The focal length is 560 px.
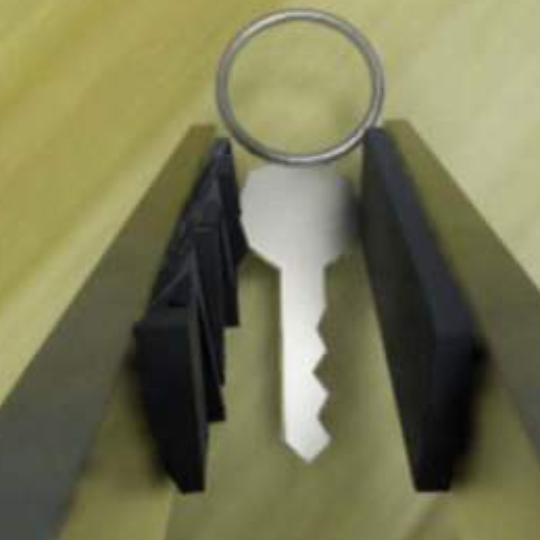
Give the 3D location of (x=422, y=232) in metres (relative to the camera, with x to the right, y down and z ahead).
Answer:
(0.015, -0.004, 0.052)

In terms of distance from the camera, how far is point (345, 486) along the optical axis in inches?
3.76

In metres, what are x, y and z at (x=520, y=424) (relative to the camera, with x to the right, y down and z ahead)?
(0.015, 0.009, 0.033)

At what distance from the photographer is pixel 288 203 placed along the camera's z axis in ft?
0.28

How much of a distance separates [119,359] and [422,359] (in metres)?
0.02

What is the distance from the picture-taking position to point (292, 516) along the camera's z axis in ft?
0.31

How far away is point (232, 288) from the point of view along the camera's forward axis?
70 millimetres

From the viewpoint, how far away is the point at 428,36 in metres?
0.11

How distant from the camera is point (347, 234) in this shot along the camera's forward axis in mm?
84

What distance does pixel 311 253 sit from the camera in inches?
3.27

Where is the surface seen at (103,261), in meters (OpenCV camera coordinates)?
(-0.014, -0.001, 0.050)

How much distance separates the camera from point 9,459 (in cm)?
3.3

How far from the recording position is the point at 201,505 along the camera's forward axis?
3.81 inches
